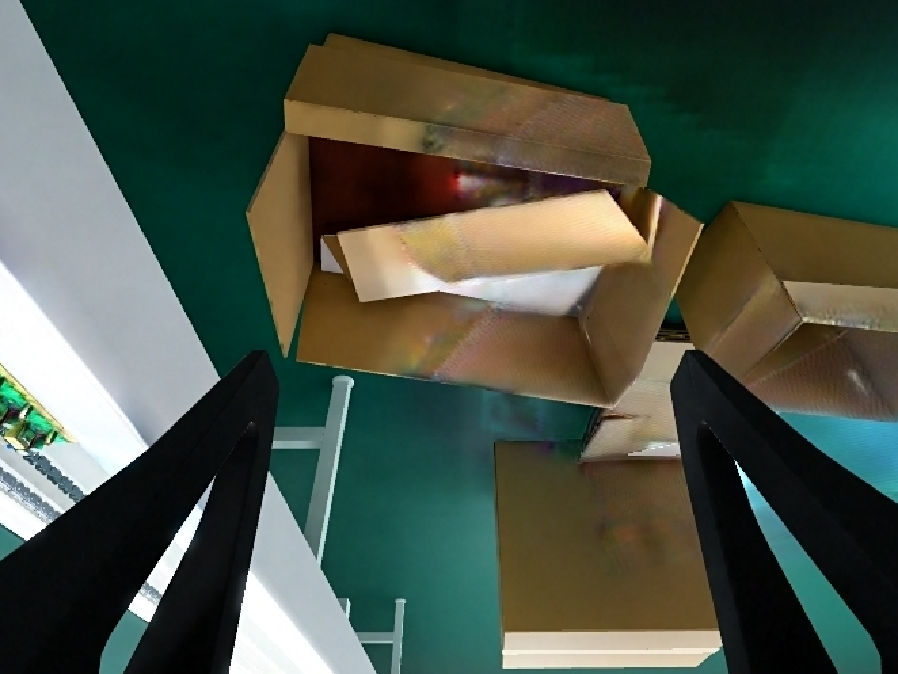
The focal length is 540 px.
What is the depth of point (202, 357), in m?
0.455
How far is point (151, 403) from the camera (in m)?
0.379
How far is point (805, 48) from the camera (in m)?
0.849
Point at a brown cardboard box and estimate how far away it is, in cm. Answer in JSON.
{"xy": [426, 227], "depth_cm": 64.1}
